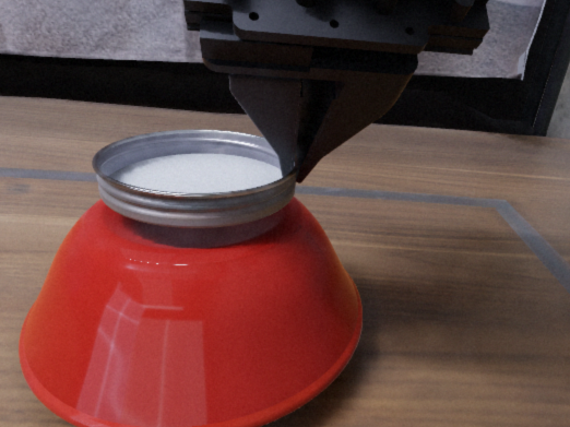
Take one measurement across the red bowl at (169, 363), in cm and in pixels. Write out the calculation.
Actual size ≈ 14.6 cm
Edge pixels: (24, 322), (362, 318)
Size in pixels = √((362 − 24)² + (322 − 318)²) = 338 px
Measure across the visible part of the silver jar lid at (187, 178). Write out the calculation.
Actual size ≈ 7.4 cm
Edge pixels: (97, 178), (295, 178)
Size in pixels = 295 − 97 = 198 px
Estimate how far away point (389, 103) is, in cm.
13.1
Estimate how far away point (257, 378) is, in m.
0.153
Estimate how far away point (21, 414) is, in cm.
16.9
